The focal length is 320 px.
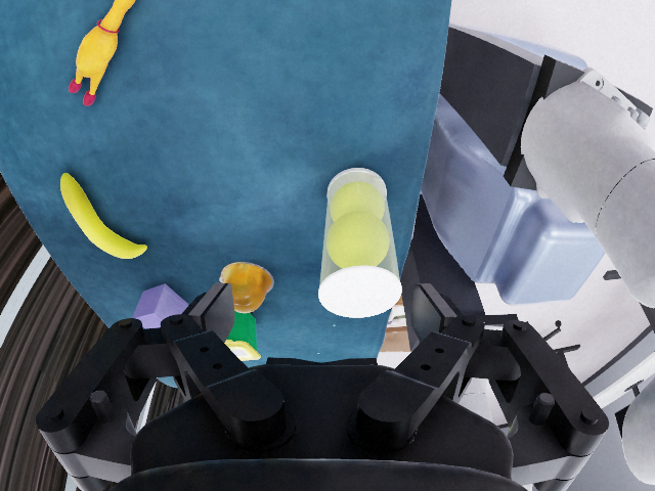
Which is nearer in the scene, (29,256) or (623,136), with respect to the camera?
(623,136)

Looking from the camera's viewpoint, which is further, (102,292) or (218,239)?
(102,292)

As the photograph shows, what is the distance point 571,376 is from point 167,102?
39.8 cm

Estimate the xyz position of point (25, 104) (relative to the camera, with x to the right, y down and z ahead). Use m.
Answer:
(-0.423, -0.197, 0.273)

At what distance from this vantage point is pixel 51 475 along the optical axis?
0.65 m

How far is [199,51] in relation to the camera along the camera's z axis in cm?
26.8

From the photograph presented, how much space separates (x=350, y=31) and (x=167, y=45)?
0.620 ft

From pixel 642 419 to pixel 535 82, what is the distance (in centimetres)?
35.4

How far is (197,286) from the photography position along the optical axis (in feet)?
1.77

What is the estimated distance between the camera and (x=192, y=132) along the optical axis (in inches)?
13.19

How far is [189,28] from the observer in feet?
0.82

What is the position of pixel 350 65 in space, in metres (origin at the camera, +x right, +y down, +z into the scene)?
(0.023, -0.180, 0.286)

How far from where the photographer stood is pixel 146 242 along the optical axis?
0.46 metres

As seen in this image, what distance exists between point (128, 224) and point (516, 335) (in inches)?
20.18

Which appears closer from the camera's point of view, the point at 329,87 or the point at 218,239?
the point at 329,87

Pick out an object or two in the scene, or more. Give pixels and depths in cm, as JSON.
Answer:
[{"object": "transparent canister", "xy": [363, 198], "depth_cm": 32.2}, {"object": "yellow banana", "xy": [91, 220], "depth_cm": 39.6}, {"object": "yellow rubber chicken", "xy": [105, 47], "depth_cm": 22.7}, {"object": "orange snack cup", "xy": [257, 279], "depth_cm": 49.0}]

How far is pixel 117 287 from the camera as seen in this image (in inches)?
21.86

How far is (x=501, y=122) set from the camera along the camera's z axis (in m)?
0.35
